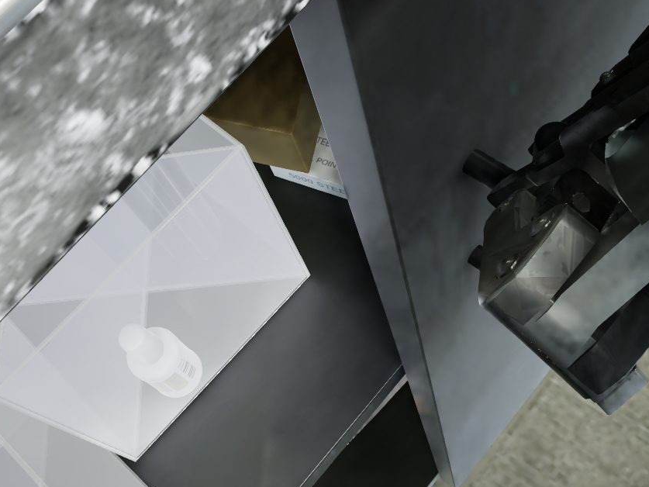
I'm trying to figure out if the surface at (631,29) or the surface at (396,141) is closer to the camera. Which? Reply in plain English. The surface at (396,141), it seems.
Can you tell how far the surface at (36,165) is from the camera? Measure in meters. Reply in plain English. Around 0.095 m.
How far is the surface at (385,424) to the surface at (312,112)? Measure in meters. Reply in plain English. Best guess: 0.412 m.
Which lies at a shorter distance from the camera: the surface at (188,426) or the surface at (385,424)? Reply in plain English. Pretty sure it's the surface at (188,426).
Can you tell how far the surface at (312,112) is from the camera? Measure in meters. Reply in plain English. The surface at (312,112) sits about 0.476 m away.
